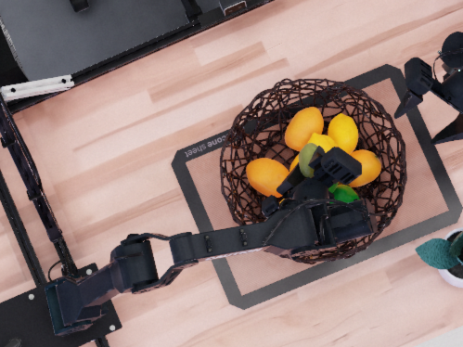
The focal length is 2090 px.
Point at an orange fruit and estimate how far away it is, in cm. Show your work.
Position in the image: (296, 133)
Edges: (285, 142), (320, 113)
Apparent span = √((320 − 285)² + (142 − 113)²) = 45 px
Actual span ≈ 7.6 cm
Depth = focal length × actual span / apparent span = 2090 × 7.6 / 45 = 353.0 cm
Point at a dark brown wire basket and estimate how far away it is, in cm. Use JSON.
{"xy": [254, 112], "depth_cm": 351.8}
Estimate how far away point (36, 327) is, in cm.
355.7
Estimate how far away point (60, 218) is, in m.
3.612
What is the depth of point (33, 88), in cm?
356.4
